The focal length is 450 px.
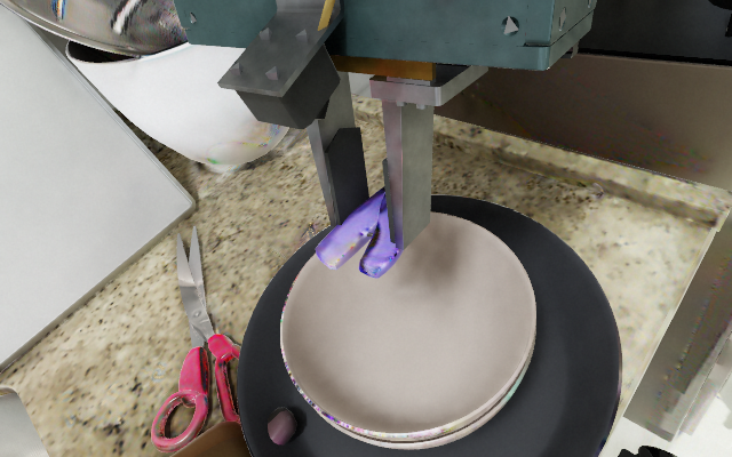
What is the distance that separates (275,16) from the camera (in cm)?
14.9

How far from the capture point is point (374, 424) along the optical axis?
25.7 cm

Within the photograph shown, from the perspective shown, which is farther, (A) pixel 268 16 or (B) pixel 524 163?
(B) pixel 524 163

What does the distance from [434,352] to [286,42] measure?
0.727 ft

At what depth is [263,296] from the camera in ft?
1.10

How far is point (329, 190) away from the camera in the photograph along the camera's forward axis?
20.4 centimetres

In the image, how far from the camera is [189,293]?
1.340 feet

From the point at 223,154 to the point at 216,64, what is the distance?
11.1 centimetres

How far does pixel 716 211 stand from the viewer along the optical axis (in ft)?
1.04

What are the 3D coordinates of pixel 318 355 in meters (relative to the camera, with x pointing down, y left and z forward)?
(0.082, 0.031, 0.290)

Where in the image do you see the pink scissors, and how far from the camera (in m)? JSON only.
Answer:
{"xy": [191, 286], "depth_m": 0.413}

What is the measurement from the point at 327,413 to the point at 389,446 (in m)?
0.04

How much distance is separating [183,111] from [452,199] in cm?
25.7

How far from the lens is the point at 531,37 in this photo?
4.34 inches

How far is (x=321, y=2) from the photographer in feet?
0.45

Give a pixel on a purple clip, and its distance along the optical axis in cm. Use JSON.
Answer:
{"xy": [339, 251], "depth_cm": 20.7}

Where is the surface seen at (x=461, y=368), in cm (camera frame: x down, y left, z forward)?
(8.9, -6.0, 28.4)

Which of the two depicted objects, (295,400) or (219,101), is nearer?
(295,400)

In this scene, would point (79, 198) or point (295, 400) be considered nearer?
point (295, 400)
